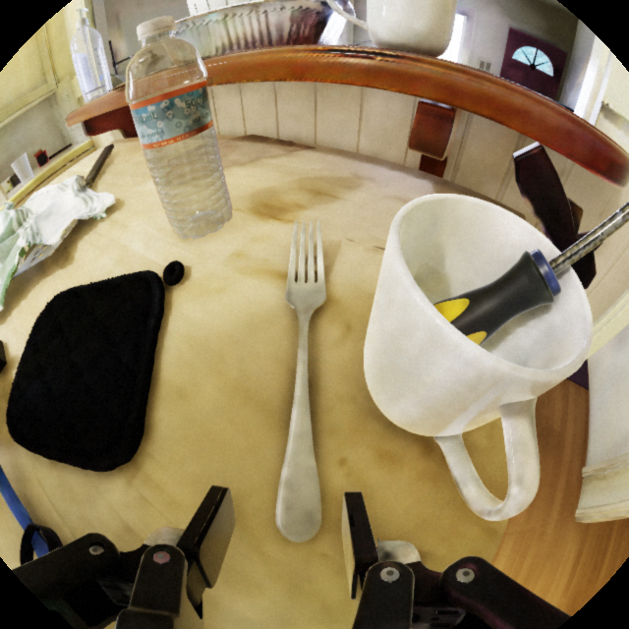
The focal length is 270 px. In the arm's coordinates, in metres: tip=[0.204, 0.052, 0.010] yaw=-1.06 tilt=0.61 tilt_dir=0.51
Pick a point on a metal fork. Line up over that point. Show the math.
Metal fork: at (300, 482)
Going straight down, the gripper lands at: (294, 500)
Offset right in the picture ≈ 0.004 m
Offset up in the picture ≈ 0.011 m
Picture right, in the arm's axes = (cos(yaw), sin(yaw)) = (cos(-1.06), sin(-1.06)) = (0.489, -0.872)
Picture up, in the arm's axes = (-sin(yaw), cos(yaw)) = (0.872, 0.489)
Move = offset right × picture right + offset up × picture up = 0.004 × (0.489, -0.872) + 0.011 × (0.872, 0.489) = (0.012, 0.002) m
Goal = tip + move = (0.204, 0.052) + (0.012, 0.002) = (0.216, 0.054) m
Length of the move = √(0.012² + 0.002²) = 0.012 m
Already lined up (within 0.02 m)? 0.012 < 0.02, so yes
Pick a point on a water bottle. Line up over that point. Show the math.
Water bottle: at (158, 71)
Going straight down, the gripper lands at: (294, 500)
Offset right in the picture ≈ -0.089 m
Offset up in the picture ≈ 0.200 m
Picture right, in the arm's axes = (cos(yaw), sin(yaw)) = (cos(-1.06), sin(-1.06)) = (0.489, -0.872)
Picture up, in the arm's axes = (-sin(yaw), cos(yaw)) = (0.872, 0.489)
Move = offset right × picture right + offset up × picture up = -0.089 × (0.489, -0.872) + 0.200 × (0.872, 0.489) = (0.131, 0.175) m
Goal = tip + move = (0.204, 0.052) + (0.131, 0.175) = (0.335, 0.227) m
Length of the move = √(0.131² + 0.175²) = 0.219 m
Already lined up (within 0.02 m)? 0.219 ≥ 0.02, so no
